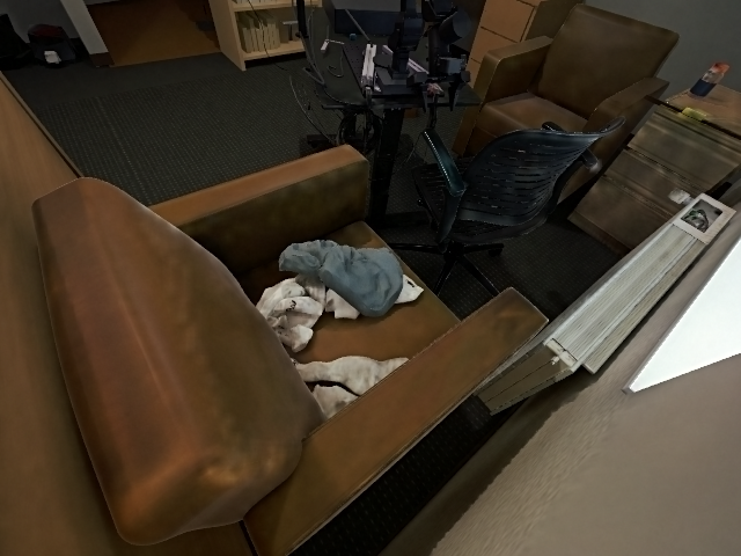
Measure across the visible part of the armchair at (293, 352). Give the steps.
True span ≈ 80.0 cm
Endpoints: (64, 381), (548, 321)
Span in the image = √((548 − 64)² + (381 − 321)²) = 488 px
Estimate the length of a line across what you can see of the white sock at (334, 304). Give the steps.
True span ≈ 9.5 cm
Endpoints: (325, 297), (351, 318)
Span in the image = √((351 − 325)² + (318 − 297)²) = 33 px
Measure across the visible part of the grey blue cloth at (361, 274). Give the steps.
True span ≈ 31.4 cm
Endpoints: (302, 243), (399, 294)
Span in the image = √((399 − 302)² + (294 − 243)²) = 110 px
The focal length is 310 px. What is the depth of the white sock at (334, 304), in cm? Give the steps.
Distance from the camera = focal length × true span ÷ span in the image = 310 × 9.5 ÷ 33 = 89.2 cm
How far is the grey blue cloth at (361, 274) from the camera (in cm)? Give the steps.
Distance from the camera = focal length × true span ÷ span in the image = 310 × 31.4 ÷ 110 = 88.5 cm
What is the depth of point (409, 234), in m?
1.740
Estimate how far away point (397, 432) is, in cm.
51.5
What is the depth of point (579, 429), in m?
0.546
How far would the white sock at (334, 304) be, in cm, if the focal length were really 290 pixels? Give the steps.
Distance from the camera = focal length × true span ÷ span in the image = 290 × 9.5 ÷ 33 = 83.5 cm
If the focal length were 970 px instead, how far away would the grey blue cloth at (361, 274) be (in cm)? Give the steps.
Distance from the camera = focal length × true span ÷ span in the image = 970 × 31.4 ÷ 110 = 276.9 cm
